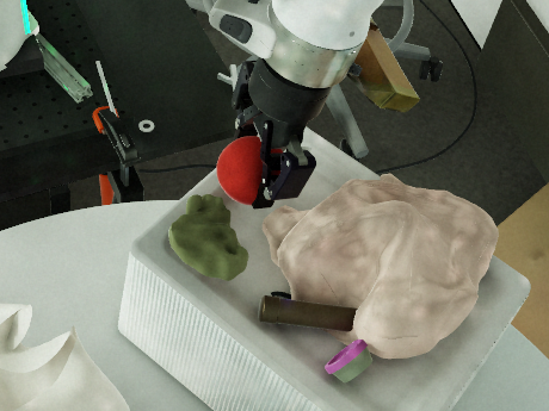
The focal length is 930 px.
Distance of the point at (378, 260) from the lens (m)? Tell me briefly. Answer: It's roughly 0.901 meters from the lens.
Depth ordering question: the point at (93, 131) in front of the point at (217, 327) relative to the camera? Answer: No.
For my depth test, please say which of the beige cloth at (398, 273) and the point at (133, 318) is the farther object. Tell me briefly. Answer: the point at (133, 318)
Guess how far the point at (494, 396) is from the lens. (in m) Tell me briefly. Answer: Close to 1.068 meters.
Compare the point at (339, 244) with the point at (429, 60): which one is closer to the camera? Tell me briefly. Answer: Closer: the point at (339, 244)
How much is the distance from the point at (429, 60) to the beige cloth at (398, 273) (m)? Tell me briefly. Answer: That's roughly 1.589 meters.
